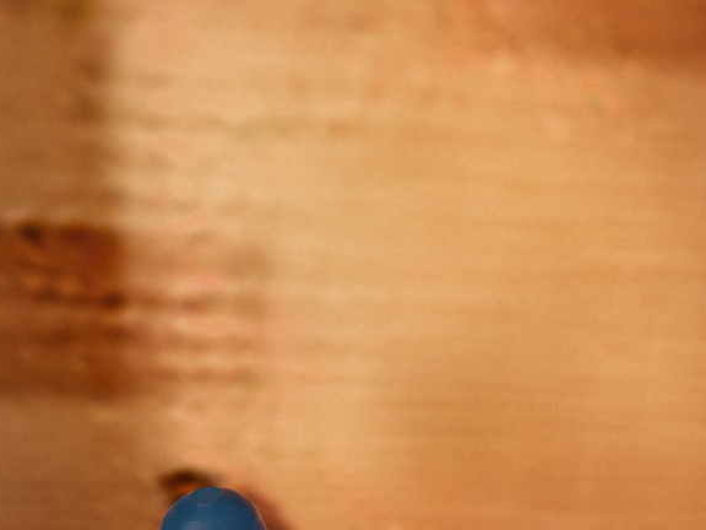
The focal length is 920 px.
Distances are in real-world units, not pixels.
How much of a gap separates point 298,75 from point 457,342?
0.167ft

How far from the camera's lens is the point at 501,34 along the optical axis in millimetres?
137

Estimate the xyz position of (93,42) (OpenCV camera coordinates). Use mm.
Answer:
(-37, -32, 135)

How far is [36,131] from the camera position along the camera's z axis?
5.46 inches

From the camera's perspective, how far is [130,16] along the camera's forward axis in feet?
0.439

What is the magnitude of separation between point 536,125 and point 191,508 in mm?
82

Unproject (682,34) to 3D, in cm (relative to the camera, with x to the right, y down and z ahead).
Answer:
(5.0, -3.5, 13.8)

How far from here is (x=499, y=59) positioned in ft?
0.453

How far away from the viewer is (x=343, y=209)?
0.145 metres

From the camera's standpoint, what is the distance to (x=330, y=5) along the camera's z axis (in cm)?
13.4

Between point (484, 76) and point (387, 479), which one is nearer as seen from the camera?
point (484, 76)

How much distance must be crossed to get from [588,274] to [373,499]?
55 mm

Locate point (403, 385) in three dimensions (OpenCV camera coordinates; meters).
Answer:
(0.009, 0.020, 0.156)

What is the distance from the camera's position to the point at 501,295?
0.151 m

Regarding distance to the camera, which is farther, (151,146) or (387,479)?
(387,479)

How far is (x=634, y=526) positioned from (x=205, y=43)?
113 millimetres

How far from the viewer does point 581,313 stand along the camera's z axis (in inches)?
6.02

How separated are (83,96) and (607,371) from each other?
0.313ft

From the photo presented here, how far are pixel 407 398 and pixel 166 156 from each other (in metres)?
0.056

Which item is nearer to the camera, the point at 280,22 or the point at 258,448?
the point at 280,22

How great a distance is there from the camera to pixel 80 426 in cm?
15.6
